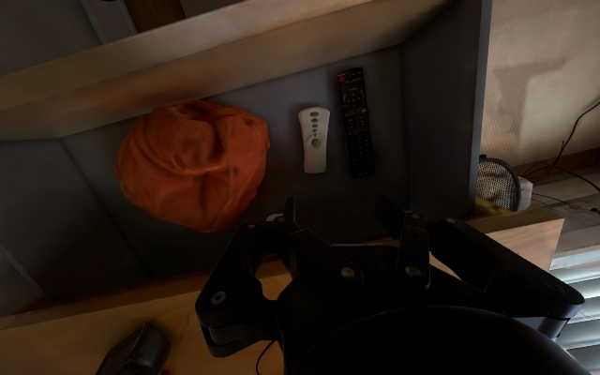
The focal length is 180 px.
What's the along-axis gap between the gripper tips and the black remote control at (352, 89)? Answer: 222 millimeters
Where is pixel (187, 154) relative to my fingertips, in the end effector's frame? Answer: 180 millimeters left, 30 millimeters up and 88 millimeters forward
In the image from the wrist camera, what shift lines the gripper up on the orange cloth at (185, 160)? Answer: 187 millimeters left and 21 millimeters up
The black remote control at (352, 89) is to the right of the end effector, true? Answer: Yes
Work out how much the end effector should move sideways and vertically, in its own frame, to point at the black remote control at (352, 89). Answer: 69 millimeters right and 125 millimeters up
